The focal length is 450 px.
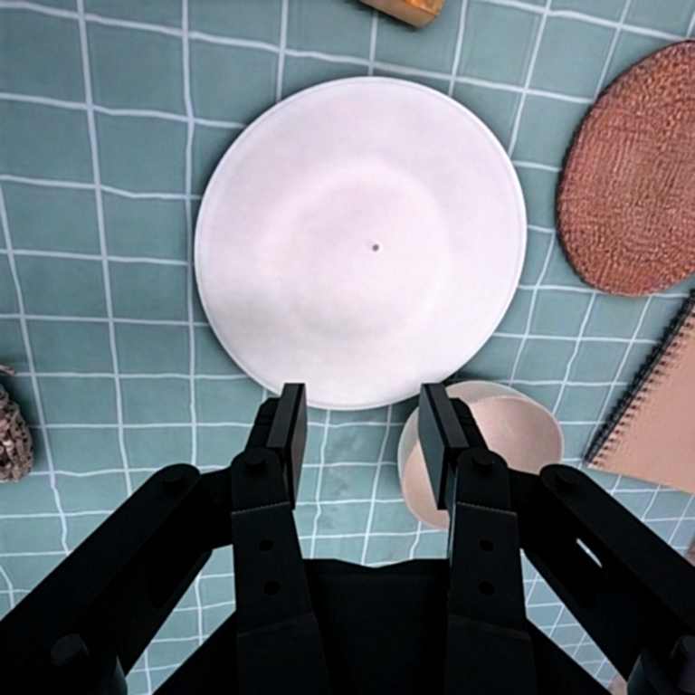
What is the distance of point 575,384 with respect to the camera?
36.7cm

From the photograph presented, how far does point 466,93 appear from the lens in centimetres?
25.9

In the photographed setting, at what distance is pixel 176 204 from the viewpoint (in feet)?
0.85

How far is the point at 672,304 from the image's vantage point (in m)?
0.35

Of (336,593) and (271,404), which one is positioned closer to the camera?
(336,593)

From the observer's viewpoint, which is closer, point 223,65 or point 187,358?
point 223,65

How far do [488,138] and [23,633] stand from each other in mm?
282

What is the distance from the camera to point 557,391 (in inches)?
14.45

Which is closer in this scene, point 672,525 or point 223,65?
point 223,65

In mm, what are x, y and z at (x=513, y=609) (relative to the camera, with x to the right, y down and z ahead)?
(26, 42, 72)

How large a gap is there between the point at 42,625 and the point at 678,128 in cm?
37.8

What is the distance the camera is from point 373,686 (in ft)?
0.22

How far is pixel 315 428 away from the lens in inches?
13.36

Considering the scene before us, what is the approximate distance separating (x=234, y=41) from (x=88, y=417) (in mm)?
245

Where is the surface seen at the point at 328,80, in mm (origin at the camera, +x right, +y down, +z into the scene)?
(-11, -145, 246)

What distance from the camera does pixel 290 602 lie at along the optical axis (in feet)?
0.24

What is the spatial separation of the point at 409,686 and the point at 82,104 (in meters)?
0.28
